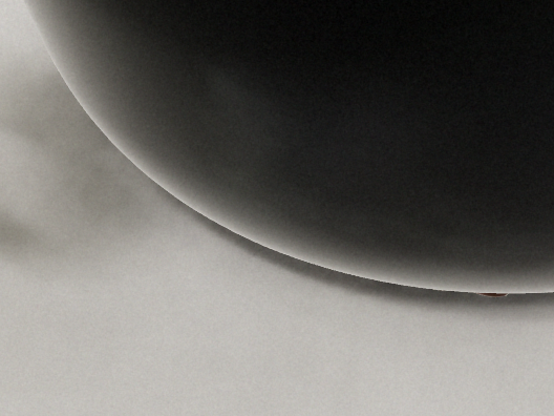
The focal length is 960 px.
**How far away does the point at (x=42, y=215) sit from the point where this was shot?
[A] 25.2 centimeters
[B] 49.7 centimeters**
[A] 25.2 centimeters

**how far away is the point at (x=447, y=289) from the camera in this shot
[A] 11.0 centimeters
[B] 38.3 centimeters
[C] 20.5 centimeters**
[C] 20.5 centimeters

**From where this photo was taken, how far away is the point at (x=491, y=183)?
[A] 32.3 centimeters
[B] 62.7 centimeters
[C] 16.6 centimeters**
[C] 16.6 centimeters

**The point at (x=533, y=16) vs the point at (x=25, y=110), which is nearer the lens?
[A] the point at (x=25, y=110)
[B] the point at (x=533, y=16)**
[B] the point at (x=533, y=16)

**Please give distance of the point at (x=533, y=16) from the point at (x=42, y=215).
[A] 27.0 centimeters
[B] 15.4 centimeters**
[B] 15.4 centimeters

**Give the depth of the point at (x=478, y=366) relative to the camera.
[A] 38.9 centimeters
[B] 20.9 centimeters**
[B] 20.9 centimeters

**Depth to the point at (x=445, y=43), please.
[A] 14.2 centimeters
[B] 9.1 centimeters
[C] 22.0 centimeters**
[A] 14.2 centimeters

